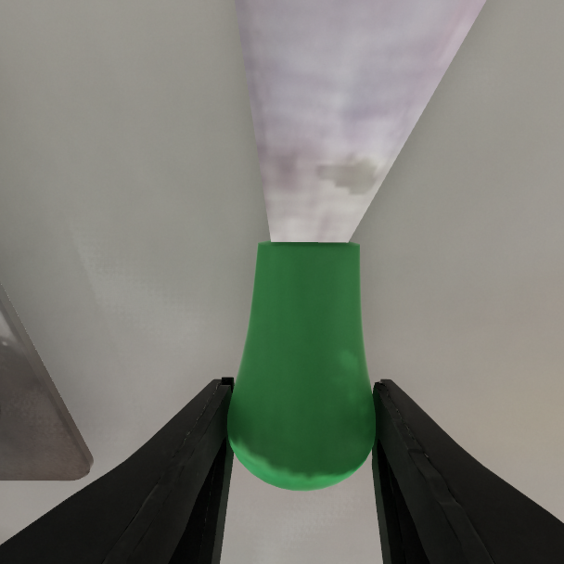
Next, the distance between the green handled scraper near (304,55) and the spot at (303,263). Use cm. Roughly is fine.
4

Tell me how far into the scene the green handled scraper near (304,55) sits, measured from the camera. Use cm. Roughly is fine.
5

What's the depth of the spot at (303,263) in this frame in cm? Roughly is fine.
7

